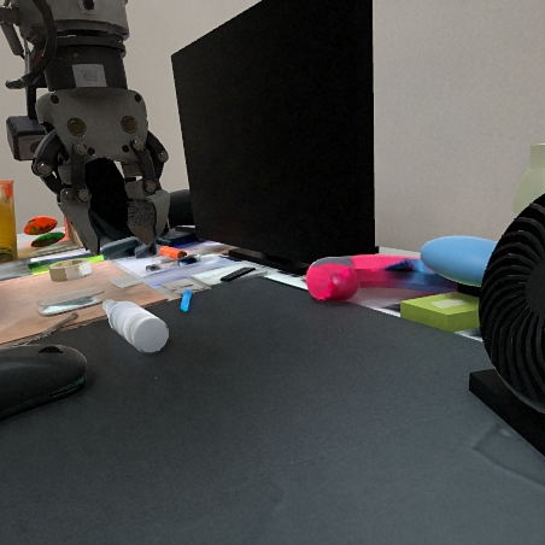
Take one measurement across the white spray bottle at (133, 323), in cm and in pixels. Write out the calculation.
True size ≈ 3.0 cm
Edges: (125, 338), (143, 308)
Size in pixels = √((143 - 125)² + (338 - 308)²) = 35 px
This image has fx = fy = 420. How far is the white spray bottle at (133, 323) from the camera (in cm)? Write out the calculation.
Distance from the camera = focal length · true size / size in pixels = 420 · 3.0 / 35 = 36.0 cm
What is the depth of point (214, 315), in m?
0.421
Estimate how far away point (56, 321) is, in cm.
44.8
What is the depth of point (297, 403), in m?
0.262
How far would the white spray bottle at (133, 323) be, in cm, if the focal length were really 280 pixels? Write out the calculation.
Distance from the camera = focal length · true size / size in pixels = 280 · 3.0 / 35 = 24.0 cm
